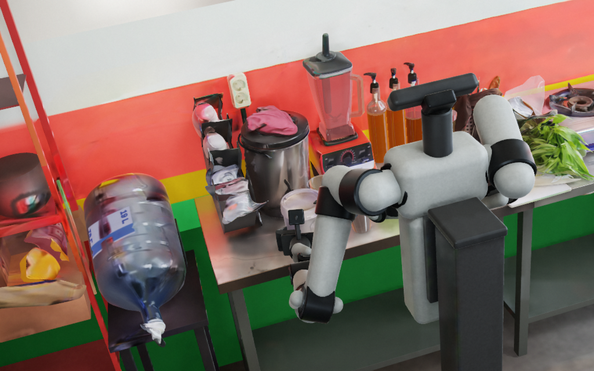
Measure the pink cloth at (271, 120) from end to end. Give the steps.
True size ≈ 14.6 cm
Edge pixels: (245, 120), (292, 120)
Size in the image = 292 - 245 = 47 px
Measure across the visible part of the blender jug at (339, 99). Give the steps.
True size ≈ 16.4 cm
Edge pixels: (315, 105), (363, 95)
Size in the image = √((363 - 315)² + (105 - 95)²) = 49 px
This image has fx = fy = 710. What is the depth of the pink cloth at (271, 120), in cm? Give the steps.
Depth = focal length × true size / size in the image = 710 × 14.6 / 47 = 220.6 cm
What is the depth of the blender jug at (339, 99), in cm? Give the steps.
Depth = focal length × true size / size in the image = 710 × 16.4 / 49 = 237.6 cm
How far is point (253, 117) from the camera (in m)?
2.213
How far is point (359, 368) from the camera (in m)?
2.512
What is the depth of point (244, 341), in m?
2.312
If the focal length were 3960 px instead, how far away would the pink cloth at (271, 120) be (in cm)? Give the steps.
Depth = focal length × true size / size in the image = 3960 × 14.6 / 47 = 1230.1 cm
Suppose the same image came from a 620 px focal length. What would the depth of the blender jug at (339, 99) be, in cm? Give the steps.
Depth = focal length × true size / size in the image = 620 × 16.4 / 49 = 207.5 cm
